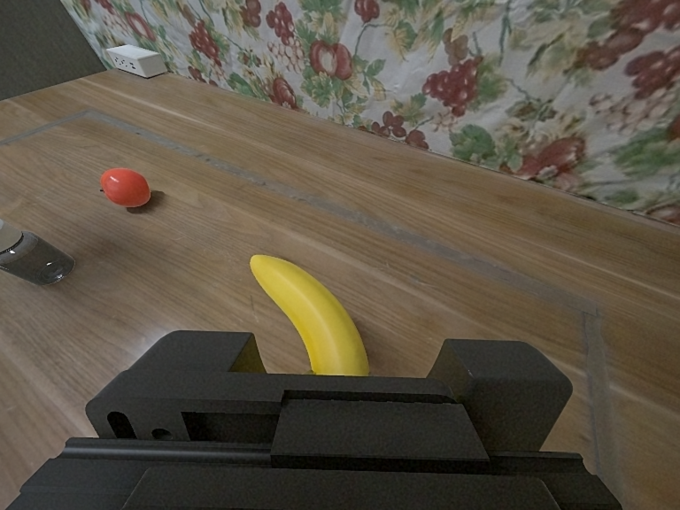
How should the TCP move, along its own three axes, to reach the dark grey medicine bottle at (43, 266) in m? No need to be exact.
left by 0.35, up by 0.02, forward by 0.13
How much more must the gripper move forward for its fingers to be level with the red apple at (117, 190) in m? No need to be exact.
0.22
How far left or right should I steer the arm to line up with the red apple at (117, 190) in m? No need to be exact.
left by 0.32
